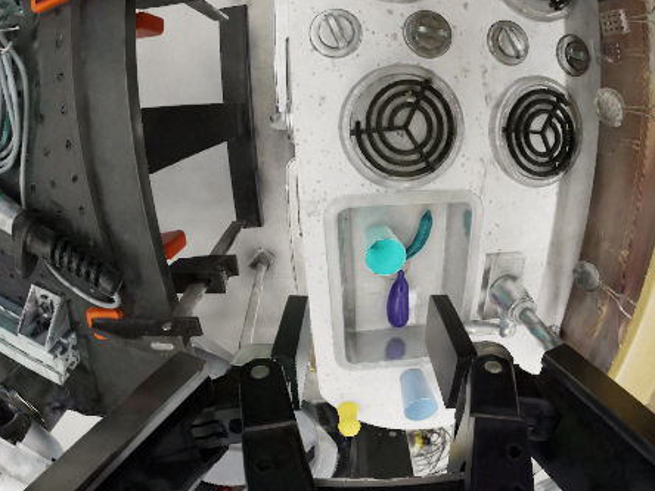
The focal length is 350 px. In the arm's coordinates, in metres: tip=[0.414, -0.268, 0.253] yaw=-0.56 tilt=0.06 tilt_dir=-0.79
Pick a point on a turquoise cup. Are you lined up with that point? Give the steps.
Turquoise cup: pixel (378, 248)
Going straight down, the gripper lands at: (339, 172)
Offset right in the image ≈ 0.054 m
Offset up in the image ≈ -0.116 m
Image right, in the arm's axes = (cos(yaw), sin(yaw)) = (cos(-0.56), sin(-0.56)) = (0.847, -0.531)
Image up, in the arm's axes = (-sin(yaw), cos(yaw)) = (0.531, 0.847)
Move = offset right × image right + offset up × image up = 0.054 × (0.847, -0.531) + (-0.116) × (0.531, 0.847) = (-0.016, -0.127) m
Target = tip + move = (0.414, -0.268) + (-0.016, -0.127) = (0.398, -0.395) m
Length of the move = √((-0.016)² + (-0.127)²) = 0.128 m
Lined up (within 0.02 m)? 0.128 ≥ 0.02, so no
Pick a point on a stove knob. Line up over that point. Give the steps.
Stove knob: pixel (337, 33)
Going straight down, the gripper lands at: (339, 172)
Offset right in the image ≈ -0.002 m
Offset up in the image ≈ 0.144 m
Image right, in the arm's axes = (cos(yaw), sin(yaw)) = (cos(-0.56), sin(-0.56)) = (0.847, -0.531)
Image up, in the arm's axes = (-sin(yaw), cos(yaw)) = (0.531, 0.847)
Move = offset right × image right + offset up × image up = -0.002 × (0.847, -0.531) + 0.144 × (0.531, 0.847) = (0.075, 0.123) m
Target = tip + move = (0.414, -0.268) + (0.075, 0.123) = (0.489, -0.145) m
Length of the move = √(0.075² + 0.123²) = 0.144 m
Lined up already (within 0.02 m)? 0.144 ≥ 0.02, so no
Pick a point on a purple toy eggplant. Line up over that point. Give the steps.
Purple toy eggplant: pixel (400, 316)
Going straight down, the gripper lands at: (339, 172)
Offset right in the image ≈ 0.085 m
Offset up in the image ≈ -0.210 m
Image right, in the arm's axes = (cos(yaw), sin(yaw)) = (cos(-0.56), sin(-0.56)) = (0.847, -0.531)
Image up, in the arm's axes = (-sin(yaw), cos(yaw)) = (0.531, 0.847)
Move = offset right × image right + offset up × image up = 0.085 × (0.847, -0.531) + (-0.210) × (0.531, 0.847) = (-0.040, -0.223) m
Target = tip + move = (0.414, -0.268) + (-0.040, -0.223) = (0.374, -0.491) m
Length of the move = √((-0.040)² + (-0.223)²) = 0.227 m
Lined up already (within 0.02 m)? 0.227 ≥ 0.02, so no
